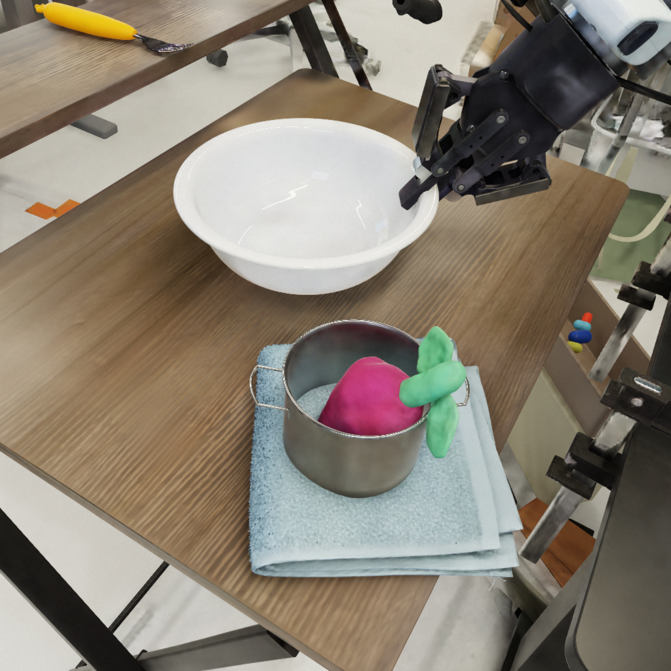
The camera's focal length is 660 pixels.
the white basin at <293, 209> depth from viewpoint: 60.8cm
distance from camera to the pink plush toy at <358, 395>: 39.2cm
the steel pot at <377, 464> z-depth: 38.8cm
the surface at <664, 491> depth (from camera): 43.4cm
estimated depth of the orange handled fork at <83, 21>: 58.6cm
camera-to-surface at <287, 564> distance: 40.0cm
